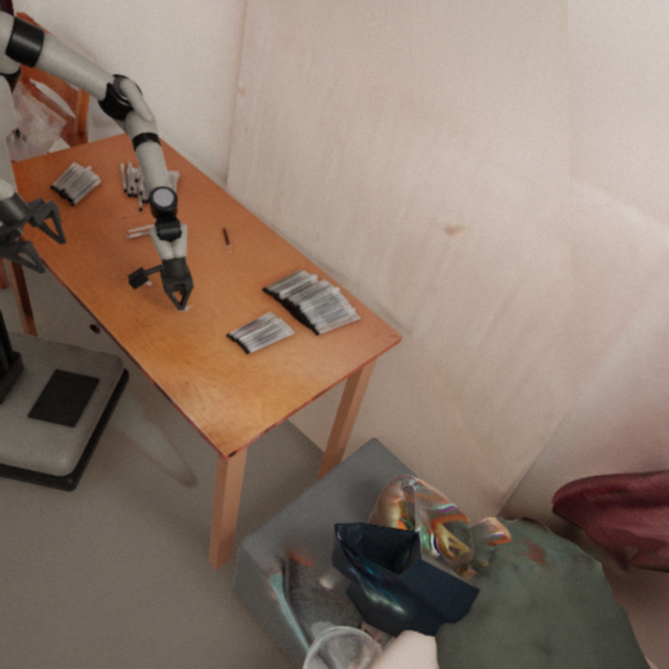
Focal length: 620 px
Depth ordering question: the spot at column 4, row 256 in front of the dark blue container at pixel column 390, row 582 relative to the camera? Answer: Yes.
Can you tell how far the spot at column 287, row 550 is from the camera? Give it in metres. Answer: 1.66 meters.
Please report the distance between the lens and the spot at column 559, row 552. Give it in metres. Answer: 1.55 meters.
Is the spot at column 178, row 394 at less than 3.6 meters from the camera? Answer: Yes.
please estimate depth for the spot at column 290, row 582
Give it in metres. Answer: 1.61 meters.
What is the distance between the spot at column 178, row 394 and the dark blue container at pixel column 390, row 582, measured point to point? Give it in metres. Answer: 0.65 meters.
